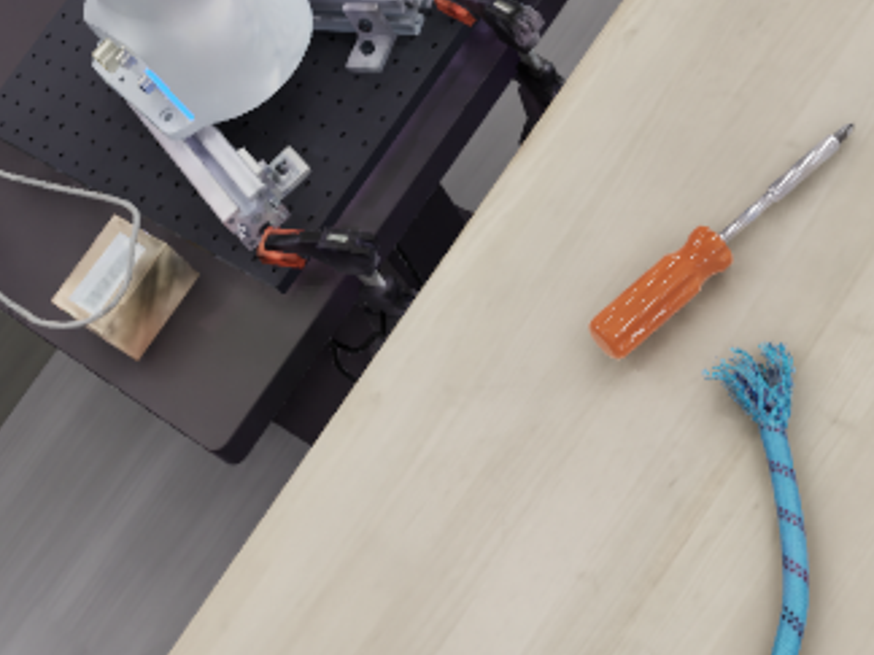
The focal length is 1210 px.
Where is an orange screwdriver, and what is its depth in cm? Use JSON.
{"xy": [673, 276], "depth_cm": 66.0}
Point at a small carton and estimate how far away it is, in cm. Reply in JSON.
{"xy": [179, 276], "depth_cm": 101.0}
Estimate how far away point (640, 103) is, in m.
0.747
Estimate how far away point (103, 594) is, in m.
1.872
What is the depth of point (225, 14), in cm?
92.1
